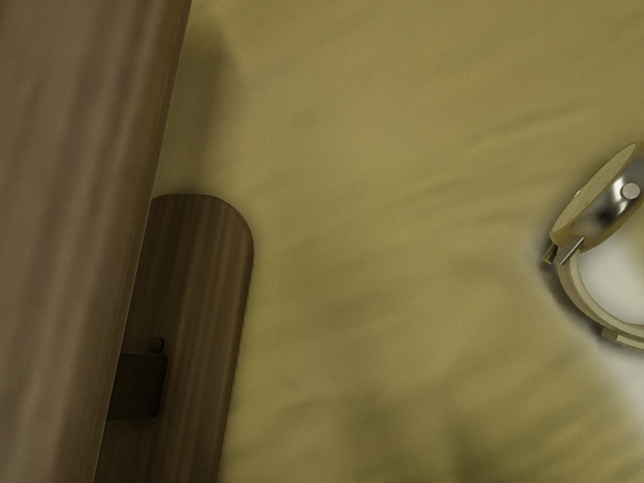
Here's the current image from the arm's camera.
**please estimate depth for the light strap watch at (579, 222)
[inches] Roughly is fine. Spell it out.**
Five inches

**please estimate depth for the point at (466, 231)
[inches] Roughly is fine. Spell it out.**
Seven inches

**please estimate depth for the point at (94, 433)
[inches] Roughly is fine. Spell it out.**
Five inches

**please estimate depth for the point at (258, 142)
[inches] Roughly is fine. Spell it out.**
Eight inches

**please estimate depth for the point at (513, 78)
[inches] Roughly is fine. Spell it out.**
Seven inches

